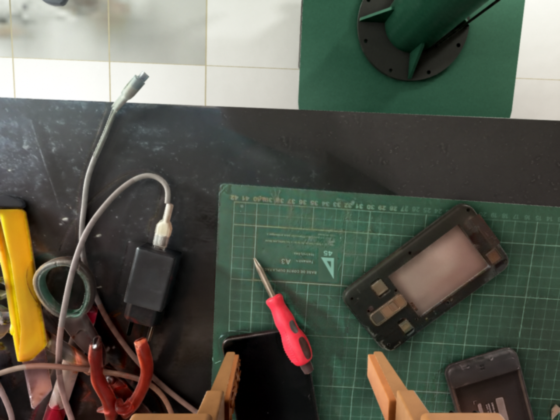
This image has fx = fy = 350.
* **distance between the black charger near (152,267) and the beige power cord near (72,368) (cm):** 10.5
* **the black open phone near (443,266) depth value (cm):** 31.6
* **camera depth of the beige power cord near (72,368) (cm):** 29.3
* **depth reading for the red handled pliers near (110,407) (cm):** 30.5
* **the black charger near (152,267) observed depth (cm):** 29.8
